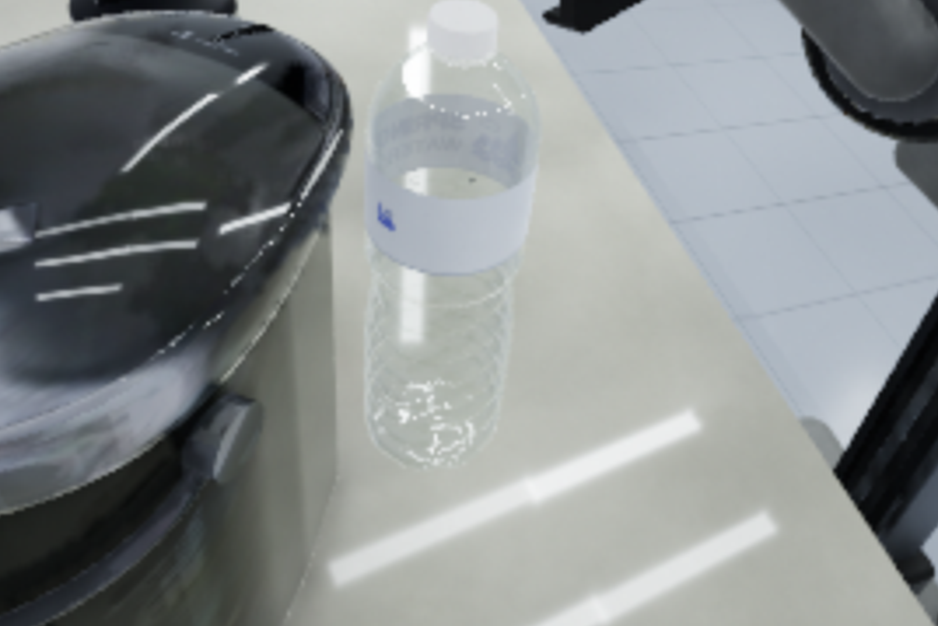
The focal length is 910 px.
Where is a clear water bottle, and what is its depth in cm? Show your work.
Location: (432, 225)
Opposite edges: (368, 257), (524, 257)
Size in the image = 524 - 368 = 156 px
Real size: about 8.2 cm
Depth = focal length * real size / size in the image = 910 * 8.2 / 156 = 47.8 cm
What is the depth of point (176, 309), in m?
0.310
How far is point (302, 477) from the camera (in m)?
0.469
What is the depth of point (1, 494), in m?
0.279
